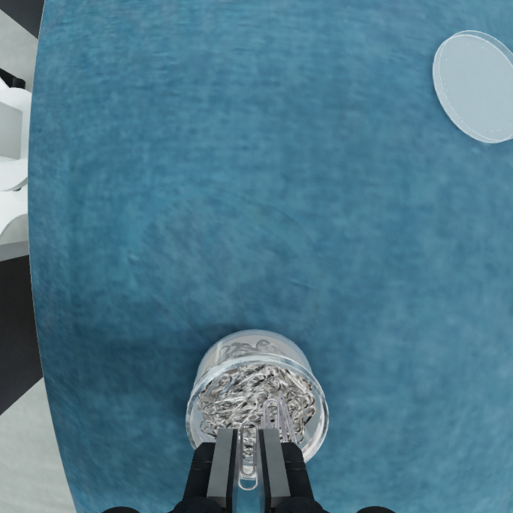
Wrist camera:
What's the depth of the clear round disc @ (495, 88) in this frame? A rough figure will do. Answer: 6 inches
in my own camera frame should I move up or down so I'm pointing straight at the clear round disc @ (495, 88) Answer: up
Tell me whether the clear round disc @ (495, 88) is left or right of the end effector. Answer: right
